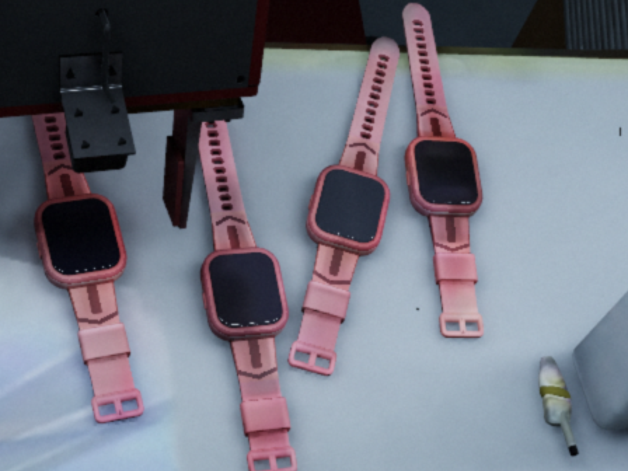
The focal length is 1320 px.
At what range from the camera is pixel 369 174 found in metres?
0.773

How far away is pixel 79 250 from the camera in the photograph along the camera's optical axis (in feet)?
2.327

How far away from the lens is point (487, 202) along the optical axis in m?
0.798

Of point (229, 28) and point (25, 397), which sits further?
point (25, 397)

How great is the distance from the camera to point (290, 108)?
31.55 inches

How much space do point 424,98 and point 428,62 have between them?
31 millimetres

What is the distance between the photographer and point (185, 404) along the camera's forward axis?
0.696m

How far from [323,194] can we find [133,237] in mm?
111

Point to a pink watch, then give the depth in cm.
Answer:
(341, 240), 74.7 cm

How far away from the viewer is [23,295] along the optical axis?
707mm

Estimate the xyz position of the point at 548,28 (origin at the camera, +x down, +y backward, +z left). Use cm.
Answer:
(-22.6, -143.3, -25.7)

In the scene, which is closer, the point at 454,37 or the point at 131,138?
the point at 131,138

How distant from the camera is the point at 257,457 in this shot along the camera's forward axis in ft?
2.244

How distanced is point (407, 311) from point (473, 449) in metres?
0.087

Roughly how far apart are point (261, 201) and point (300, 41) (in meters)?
0.612

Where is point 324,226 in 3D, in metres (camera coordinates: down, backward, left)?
(-0.005, -0.748, -0.006)

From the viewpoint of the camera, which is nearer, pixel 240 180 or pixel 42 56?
pixel 42 56

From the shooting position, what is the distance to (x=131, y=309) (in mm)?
716
